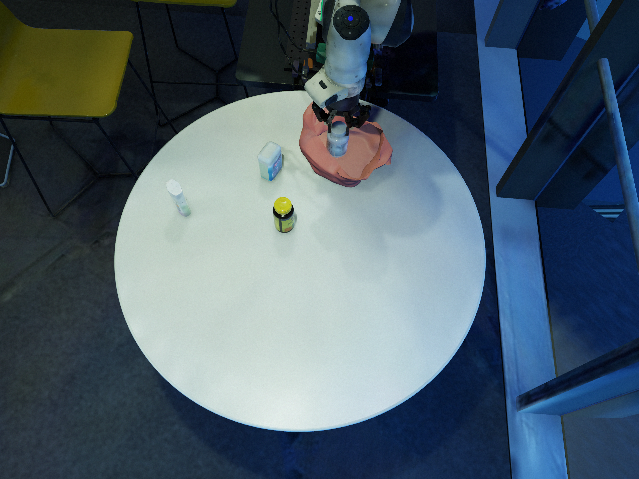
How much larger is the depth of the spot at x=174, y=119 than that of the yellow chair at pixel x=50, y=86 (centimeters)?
82 cm.

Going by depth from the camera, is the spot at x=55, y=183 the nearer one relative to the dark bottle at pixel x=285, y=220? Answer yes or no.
No.

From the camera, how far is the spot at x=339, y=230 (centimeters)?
135 cm.

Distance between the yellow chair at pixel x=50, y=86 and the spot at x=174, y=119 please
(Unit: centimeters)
86 cm.

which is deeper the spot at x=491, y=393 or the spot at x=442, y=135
The spot at x=442, y=135.

